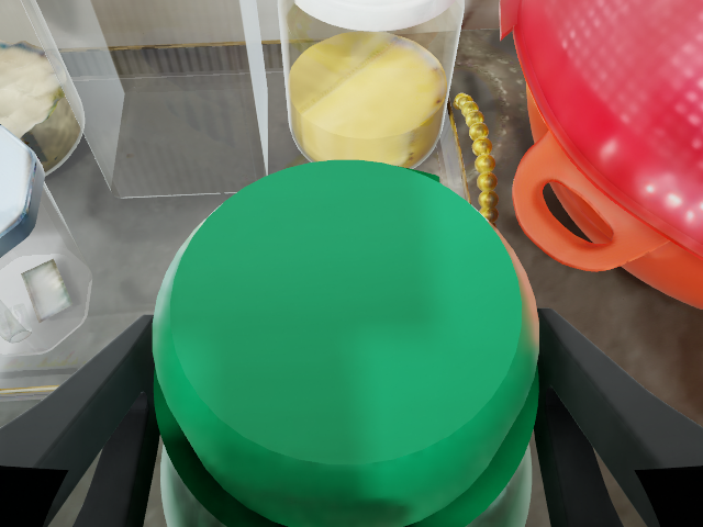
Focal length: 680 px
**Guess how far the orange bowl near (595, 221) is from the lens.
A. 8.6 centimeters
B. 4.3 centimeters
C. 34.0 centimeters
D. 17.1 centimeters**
C. 34.0 centimeters

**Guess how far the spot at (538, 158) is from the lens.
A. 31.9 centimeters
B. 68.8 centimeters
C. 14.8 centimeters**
A. 31.9 centimeters

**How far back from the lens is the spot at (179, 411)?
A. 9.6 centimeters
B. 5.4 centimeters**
A. 9.6 centimeters

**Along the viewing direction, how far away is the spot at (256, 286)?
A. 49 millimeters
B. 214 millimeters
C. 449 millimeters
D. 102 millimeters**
D. 102 millimeters

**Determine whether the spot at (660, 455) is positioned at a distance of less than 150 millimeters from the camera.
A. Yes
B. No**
A. Yes

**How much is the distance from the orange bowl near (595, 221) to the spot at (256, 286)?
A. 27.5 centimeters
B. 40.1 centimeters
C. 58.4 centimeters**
A. 27.5 centimeters

